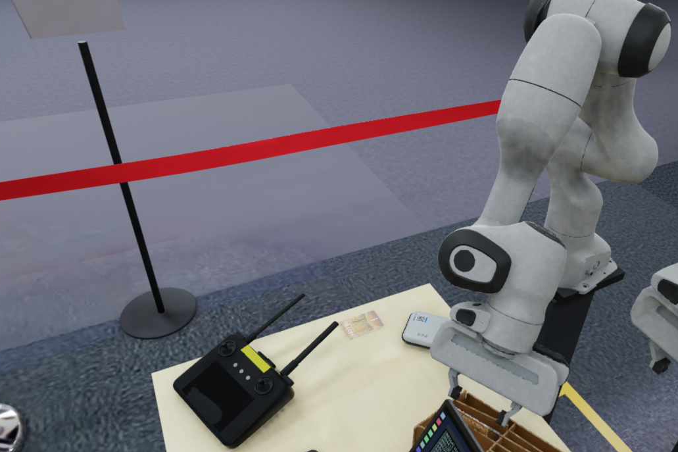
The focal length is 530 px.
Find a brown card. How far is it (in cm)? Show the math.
Location: (357, 323)
Edge pixels: (342, 330), (379, 318)
Size in the image = √((379 - 342)² + (330 - 318)²) = 39 px
Physical size ≈ 8.5 cm
Depth = focal length × physical size / size in the image = 530 × 8.5 / 39 = 115.5 cm
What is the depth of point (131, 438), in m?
1.685
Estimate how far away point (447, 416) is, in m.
0.723
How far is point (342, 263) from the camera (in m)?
2.447
